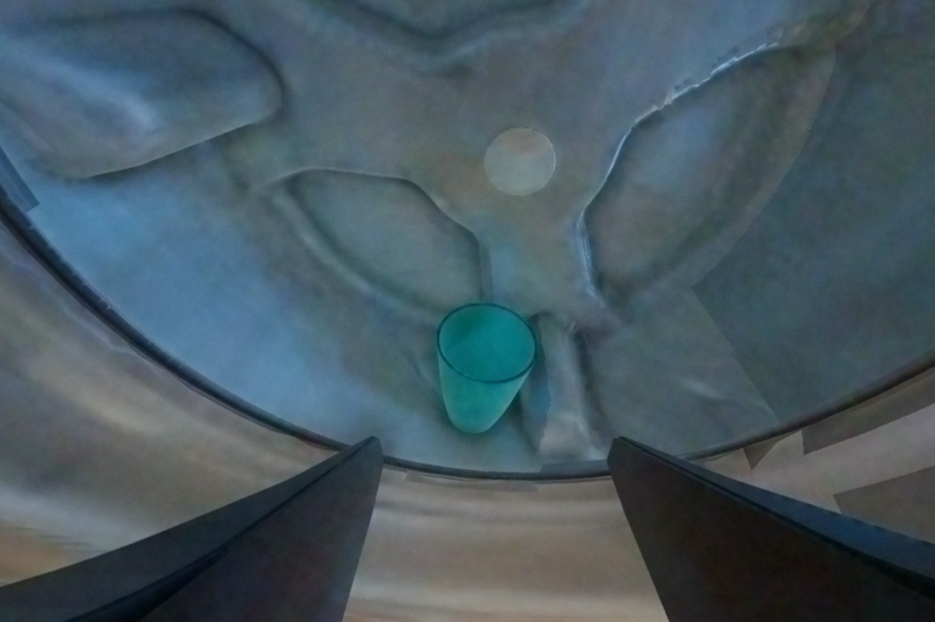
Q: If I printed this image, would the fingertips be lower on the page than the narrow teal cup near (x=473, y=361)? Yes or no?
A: yes
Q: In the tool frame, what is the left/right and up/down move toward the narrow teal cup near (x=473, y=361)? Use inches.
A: 0.2 inches left and 1.0 inches down
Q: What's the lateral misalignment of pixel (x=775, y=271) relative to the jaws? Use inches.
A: 4.4 inches right
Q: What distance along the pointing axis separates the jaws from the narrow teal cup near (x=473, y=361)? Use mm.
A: about 64 millimetres
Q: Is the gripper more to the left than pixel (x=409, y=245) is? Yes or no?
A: no
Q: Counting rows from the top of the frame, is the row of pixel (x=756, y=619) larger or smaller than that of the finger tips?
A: larger
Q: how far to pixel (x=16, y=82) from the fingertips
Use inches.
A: about 5.3 inches
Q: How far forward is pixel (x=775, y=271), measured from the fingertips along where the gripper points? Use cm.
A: about 5.9 centimetres
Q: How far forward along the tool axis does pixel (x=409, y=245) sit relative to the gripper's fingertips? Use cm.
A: about 10.3 centimetres
